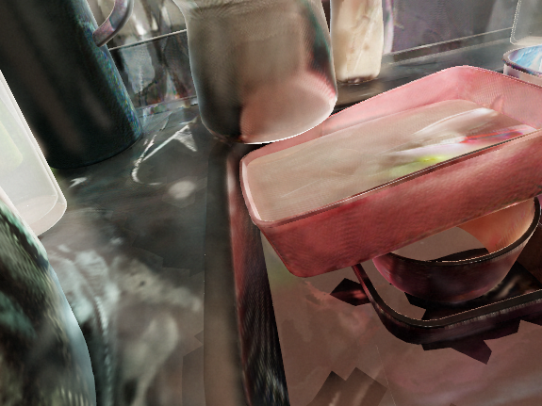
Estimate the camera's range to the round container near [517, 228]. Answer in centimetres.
It's about 24.4 cm away.
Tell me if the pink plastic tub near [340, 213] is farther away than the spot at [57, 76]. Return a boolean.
False
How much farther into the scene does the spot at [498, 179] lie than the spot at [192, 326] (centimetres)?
Just about 5.5 cm.
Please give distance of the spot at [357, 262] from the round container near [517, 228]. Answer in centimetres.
I'd say 12.5 cm.
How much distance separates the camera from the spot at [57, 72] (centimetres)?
I'd estimate 25.8 cm.
